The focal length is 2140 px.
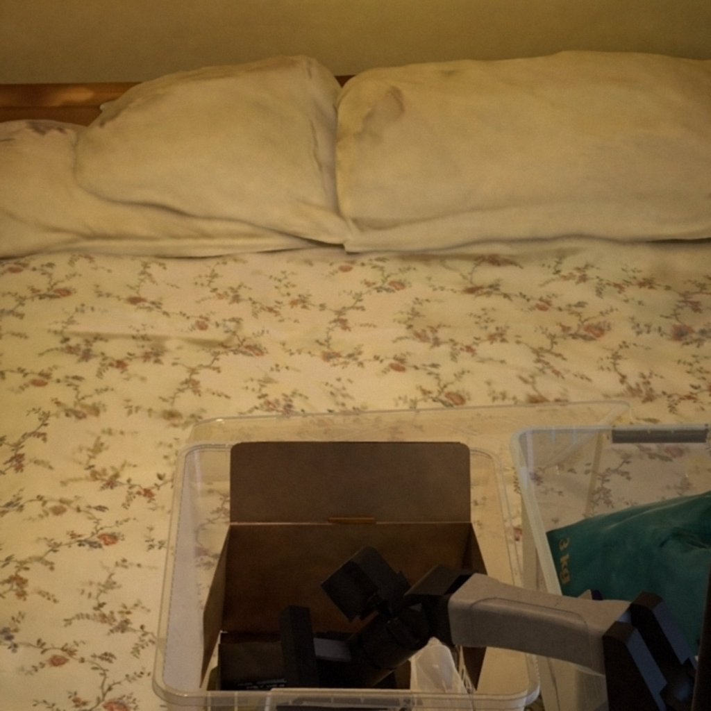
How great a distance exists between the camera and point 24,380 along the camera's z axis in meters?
3.203

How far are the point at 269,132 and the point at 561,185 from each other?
0.507 meters

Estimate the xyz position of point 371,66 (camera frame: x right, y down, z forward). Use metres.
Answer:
(0.031, -0.550, 4.060)

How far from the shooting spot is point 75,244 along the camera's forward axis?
3.549 meters

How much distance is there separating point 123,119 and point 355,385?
0.752 m

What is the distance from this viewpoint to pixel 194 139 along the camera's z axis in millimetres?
3623

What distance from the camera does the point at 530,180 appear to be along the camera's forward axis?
3.618 meters

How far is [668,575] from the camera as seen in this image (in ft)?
7.585

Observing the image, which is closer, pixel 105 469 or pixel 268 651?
pixel 268 651

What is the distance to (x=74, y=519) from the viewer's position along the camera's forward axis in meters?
2.852

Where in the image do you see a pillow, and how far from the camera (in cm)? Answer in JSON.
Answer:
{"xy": [610, 181], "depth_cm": 364.8}

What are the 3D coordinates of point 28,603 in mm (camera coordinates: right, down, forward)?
(-406, 309, 2656)

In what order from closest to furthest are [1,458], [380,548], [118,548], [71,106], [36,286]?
[380,548] < [118,548] < [1,458] < [36,286] < [71,106]

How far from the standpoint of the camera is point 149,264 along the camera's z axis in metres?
3.539

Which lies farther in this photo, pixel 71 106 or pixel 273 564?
pixel 71 106

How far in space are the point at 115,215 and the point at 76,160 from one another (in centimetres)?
13.0

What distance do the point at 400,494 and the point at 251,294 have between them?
113.3 centimetres

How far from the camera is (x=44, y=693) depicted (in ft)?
8.246
